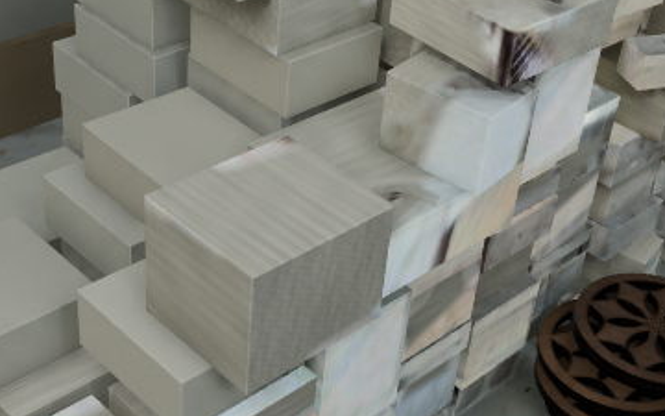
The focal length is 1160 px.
Query: i need the depth for the spot at pixel x=290, y=344
[A] 38.4 cm
[B] 104.2 cm
[C] 63.3 cm
[D] 171.5 cm
Result: C
Query: i need the depth for the spot at pixel x=300, y=330
[A] 63.2 cm
[B] 34.9 cm
Result: A
Query: i need the depth for the wooden block at x=246, y=278
[A] 111.8 cm
[B] 30.4 cm
[C] 58.3 cm
[D] 15.8 cm
Result: C
Query: i need the depth for the spot at pixel x=128, y=84
[A] 86.0 cm
[B] 257.6 cm
[C] 148.8 cm
[D] 49.7 cm
Result: A
Query: i need the depth for the spot at pixel x=603, y=169
[A] 93.0 cm
[B] 62.7 cm
[C] 138.0 cm
Result: A
Query: i need the depth for the spot at pixel x=351, y=34
[A] 146.4 cm
[B] 76.9 cm
Result: B
